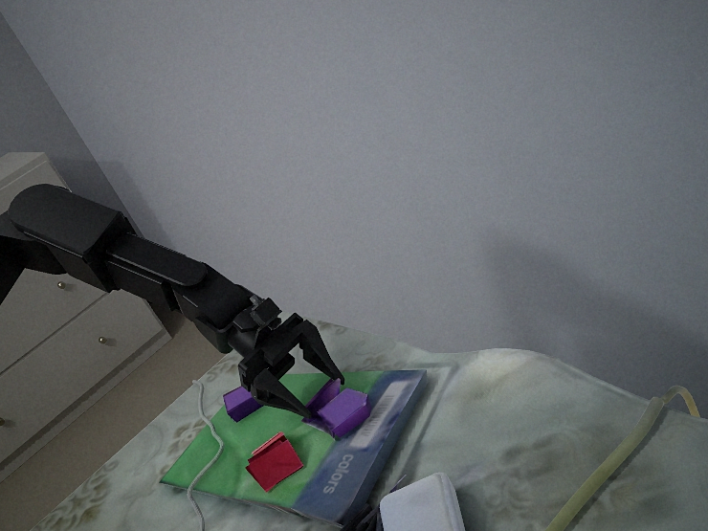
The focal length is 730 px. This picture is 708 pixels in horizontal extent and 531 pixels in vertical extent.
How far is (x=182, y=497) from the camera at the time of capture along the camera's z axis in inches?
36.30

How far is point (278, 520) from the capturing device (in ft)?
2.691

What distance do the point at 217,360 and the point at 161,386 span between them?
23.3cm

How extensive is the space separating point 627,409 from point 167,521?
1.816 feet

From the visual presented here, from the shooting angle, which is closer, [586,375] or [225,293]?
[586,375]

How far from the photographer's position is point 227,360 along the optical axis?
3.784ft

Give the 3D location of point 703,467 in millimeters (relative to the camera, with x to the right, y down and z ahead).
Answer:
(314, 181, 658)

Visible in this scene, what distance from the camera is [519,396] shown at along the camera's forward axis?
0.826m

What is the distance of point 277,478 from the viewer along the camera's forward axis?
0.841m

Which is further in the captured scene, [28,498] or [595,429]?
[28,498]

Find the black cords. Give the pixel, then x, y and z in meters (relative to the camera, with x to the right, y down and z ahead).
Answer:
(349, 529), at (-0.004, 0.270, 0.748)

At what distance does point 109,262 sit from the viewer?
0.988 metres

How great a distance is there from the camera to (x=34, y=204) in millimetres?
1023

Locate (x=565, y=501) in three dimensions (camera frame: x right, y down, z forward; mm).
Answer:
(199, 222, 688)

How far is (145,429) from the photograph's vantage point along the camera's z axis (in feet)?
3.565

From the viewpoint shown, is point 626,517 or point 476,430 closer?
point 626,517

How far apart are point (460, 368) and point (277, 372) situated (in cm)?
23.0

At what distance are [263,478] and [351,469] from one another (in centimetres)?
10.8

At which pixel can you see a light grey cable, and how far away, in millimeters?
(201, 405), 1055 millimeters
